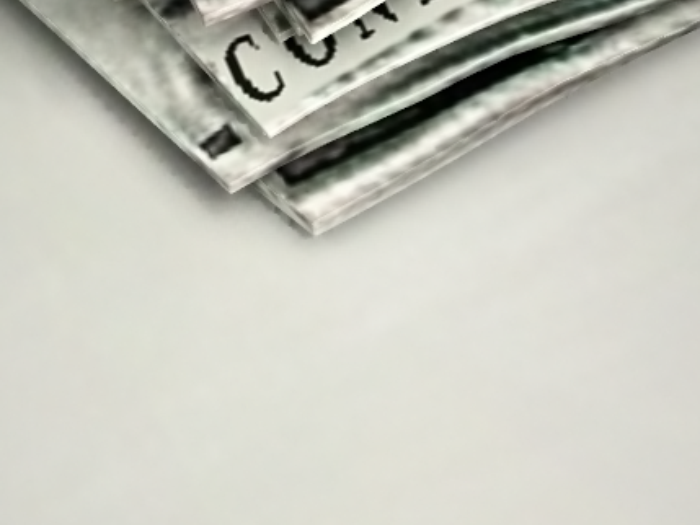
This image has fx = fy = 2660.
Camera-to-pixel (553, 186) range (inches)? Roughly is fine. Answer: Pixel (553, 186) sits about 29 inches away.
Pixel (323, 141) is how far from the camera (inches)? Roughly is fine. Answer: Somewhere near 29 inches.
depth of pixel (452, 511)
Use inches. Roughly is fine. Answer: I'd estimate 27 inches.
